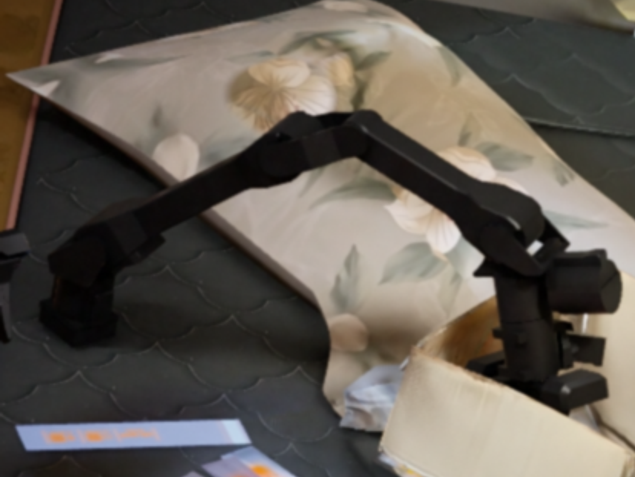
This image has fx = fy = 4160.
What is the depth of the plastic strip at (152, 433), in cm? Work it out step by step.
Physical span ≈ 24.5 cm
Endpoints: (21, 438), (245, 431)
Span in pixels = √((245 - 21)² + (438 - 431)²) = 224 px
Distance = focal length · physical span / span in pixels = 4160 · 24.5 / 224 = 455.0 cm
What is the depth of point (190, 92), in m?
4.805
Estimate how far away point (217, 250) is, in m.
4.763
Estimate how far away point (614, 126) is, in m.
5.234
